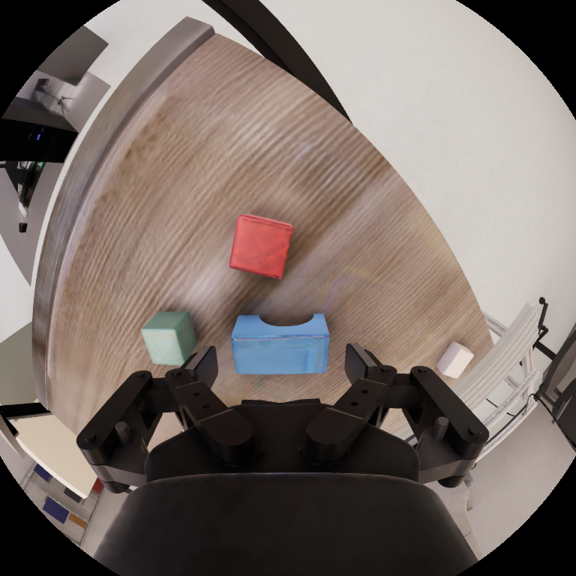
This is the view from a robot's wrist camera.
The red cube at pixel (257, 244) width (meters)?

roughly 0.029 meters

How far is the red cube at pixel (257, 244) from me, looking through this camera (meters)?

Roughly 0.116 meters.

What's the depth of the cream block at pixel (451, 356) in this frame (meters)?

Close to 0.171 meters.

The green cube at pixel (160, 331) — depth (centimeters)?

Approximately 13.3 centimeters.

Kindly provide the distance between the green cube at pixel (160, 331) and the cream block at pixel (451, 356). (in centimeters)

Approximately 24.3 centimeters.

